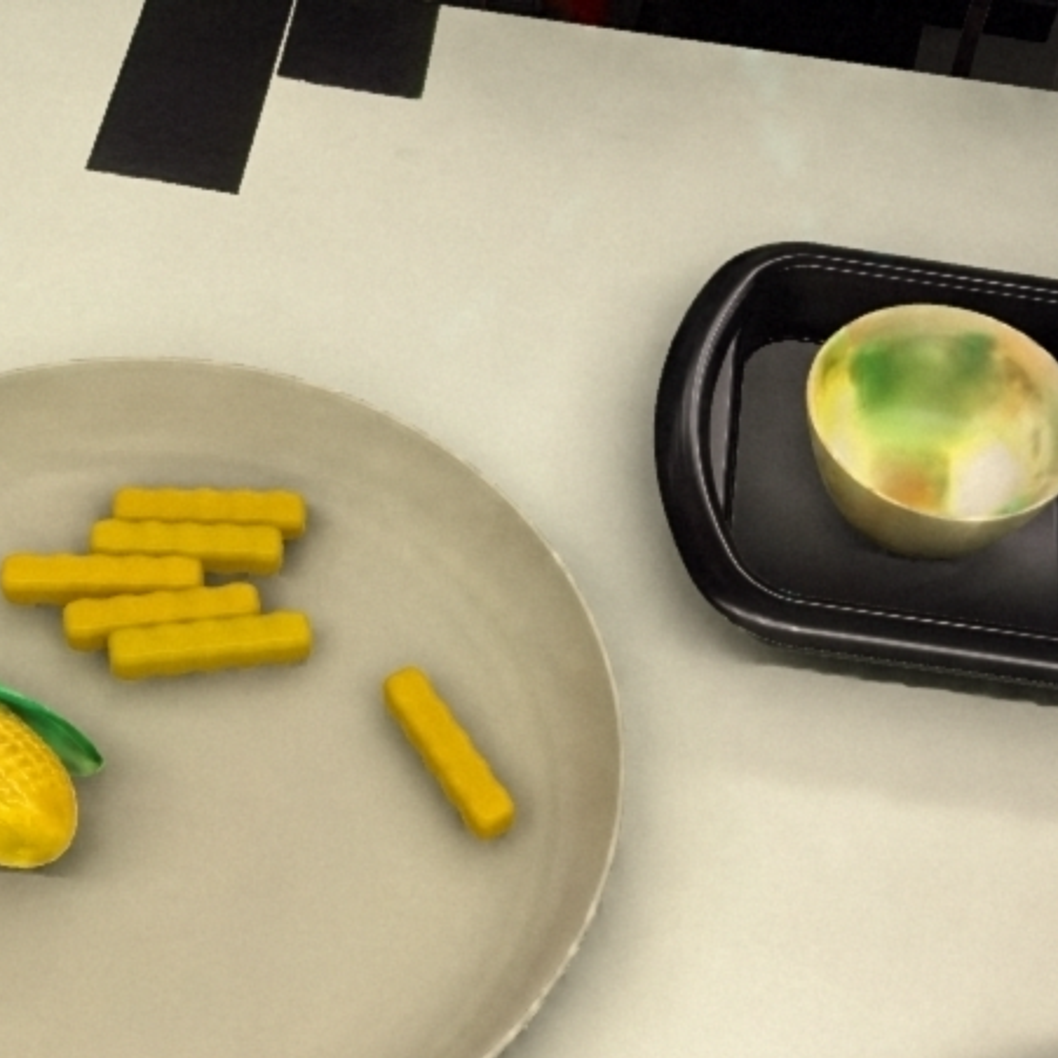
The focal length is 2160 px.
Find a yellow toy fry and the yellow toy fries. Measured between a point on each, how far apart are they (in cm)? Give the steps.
Yellow toy fry: at (130, 571), depth: about 59.1 cm
Yellow toy fries: at (289, 519), depth: about 60.3 cm
Offset in the image plane: about 4.5 cm
Depth offset = 60.3 - 59.1 = 1.2 cm
Distance = sqrt(offset in the image plane^2 + depth offset^2) = sqrt(4.5^2 + 1.2^2) = 4.7 cm
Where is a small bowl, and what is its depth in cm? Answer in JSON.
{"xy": [941, 425], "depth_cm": 65.9}
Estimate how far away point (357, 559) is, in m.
0.61
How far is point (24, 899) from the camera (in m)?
0.55
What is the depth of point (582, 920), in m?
0.52
